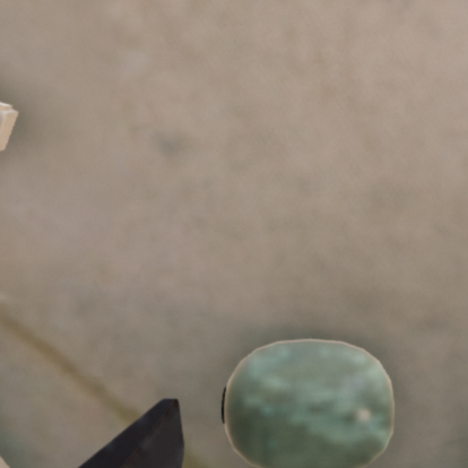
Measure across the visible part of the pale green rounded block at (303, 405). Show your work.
Physical size ~ 3.5 cm
Edges: (221, 405), (394, 405)
Size in pixels = 394 - 221 = 173 px
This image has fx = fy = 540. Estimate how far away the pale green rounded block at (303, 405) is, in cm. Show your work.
Depth = focal length * physical size / size in pixels = 540 * 3.5 / 173 = 10.9 cm
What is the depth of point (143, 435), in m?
0.09
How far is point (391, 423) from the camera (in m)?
0.11
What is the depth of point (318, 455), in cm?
10.2
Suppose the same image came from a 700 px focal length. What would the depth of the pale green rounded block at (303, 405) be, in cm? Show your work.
Depth = focal length * physical size / size in pixels = 700 * 3.5 / 173 = 14.2 cm
